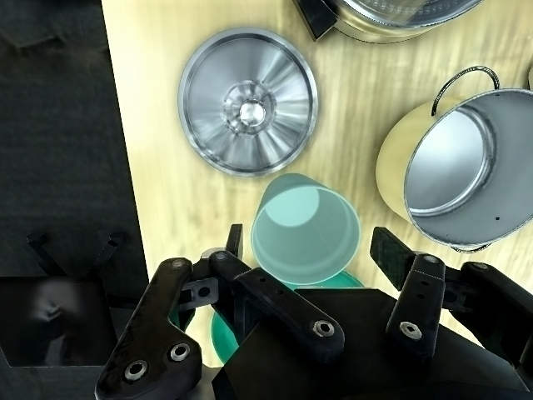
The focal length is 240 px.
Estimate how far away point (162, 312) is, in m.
0.077
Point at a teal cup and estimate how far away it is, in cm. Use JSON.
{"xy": [288, 245], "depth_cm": 21.6}
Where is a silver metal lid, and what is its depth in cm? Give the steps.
Pixel: (260, 95)
Edge pixels: (177, 102), (317, 102)
Apparent size = 317 − 177 = 140 px
Real size ≈ 11.8 cm
Distance = focal length × real size ÷ apparent size = 240 × 11.8 ÷ 140 = 20.2 cm
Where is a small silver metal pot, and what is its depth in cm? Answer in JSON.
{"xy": [487, 179], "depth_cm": 23.0}
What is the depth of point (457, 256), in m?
0.265
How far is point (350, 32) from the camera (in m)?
0.187
